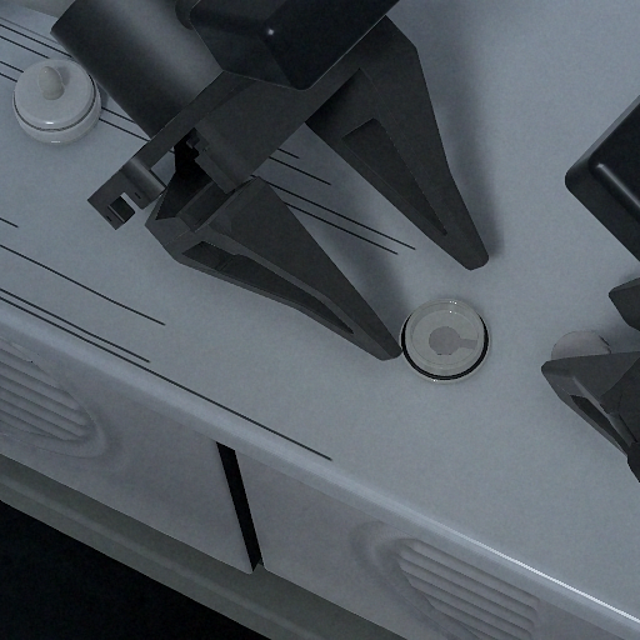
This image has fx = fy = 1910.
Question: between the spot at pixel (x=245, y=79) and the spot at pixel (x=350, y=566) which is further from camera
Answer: The spot at pixel (x=350, y=566)

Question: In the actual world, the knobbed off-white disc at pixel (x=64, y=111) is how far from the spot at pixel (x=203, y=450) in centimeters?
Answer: 17.7 centimetres

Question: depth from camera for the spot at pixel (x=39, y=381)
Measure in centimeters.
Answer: 81.1 centimetres

